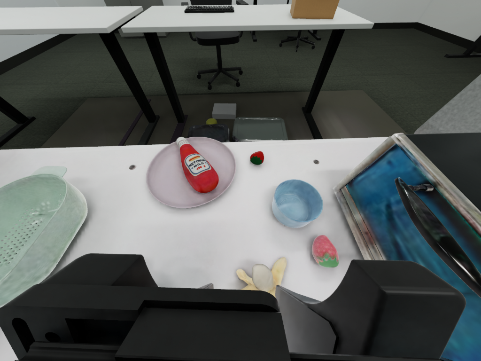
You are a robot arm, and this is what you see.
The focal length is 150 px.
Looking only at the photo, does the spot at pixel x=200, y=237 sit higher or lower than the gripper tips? The spot at pixel x=200, y=237 is higher in the photo.
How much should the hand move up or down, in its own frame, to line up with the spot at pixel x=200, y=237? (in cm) The gripper should go 10cm down.
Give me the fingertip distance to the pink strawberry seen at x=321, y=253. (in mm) 245mm.
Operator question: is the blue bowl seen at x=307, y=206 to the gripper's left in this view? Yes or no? no
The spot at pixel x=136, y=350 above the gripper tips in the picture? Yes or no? No.
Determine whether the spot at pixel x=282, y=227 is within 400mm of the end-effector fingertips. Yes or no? yes
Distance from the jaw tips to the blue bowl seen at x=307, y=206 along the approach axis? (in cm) Still 28cm.
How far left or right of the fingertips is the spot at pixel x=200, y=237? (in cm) Close to 11cm left.
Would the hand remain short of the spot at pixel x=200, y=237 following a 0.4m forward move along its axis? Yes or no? no
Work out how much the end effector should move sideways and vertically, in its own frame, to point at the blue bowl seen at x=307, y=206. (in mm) You'd move 168mm right and 44mm down.
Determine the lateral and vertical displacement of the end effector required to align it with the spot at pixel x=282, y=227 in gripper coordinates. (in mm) It's 93mm right and 83mm down.
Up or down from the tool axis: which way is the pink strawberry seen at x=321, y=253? It's down in the gripper's frame.
